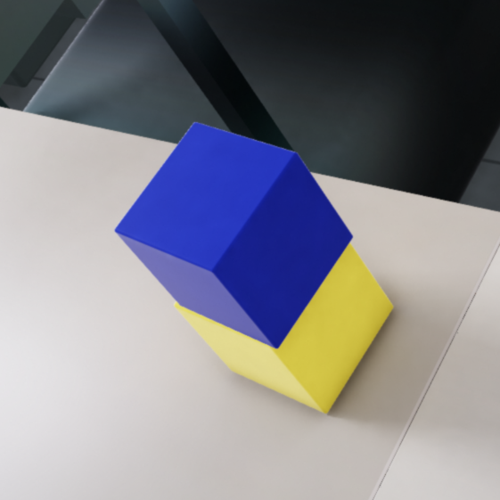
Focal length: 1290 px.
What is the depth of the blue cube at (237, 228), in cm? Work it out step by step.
Real span ~ 8.3 cm
Endpoints: (156, 173), (320, 285)
Span in the image = sqrt((320 - 156)**2 + (285 - 173)**2) = 199 px
Distance = focal length * real span / span in the image = 1290 * 8.3 / 199 = 53.8 cm
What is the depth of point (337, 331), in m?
0.56
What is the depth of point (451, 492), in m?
0.52
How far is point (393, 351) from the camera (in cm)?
57.8
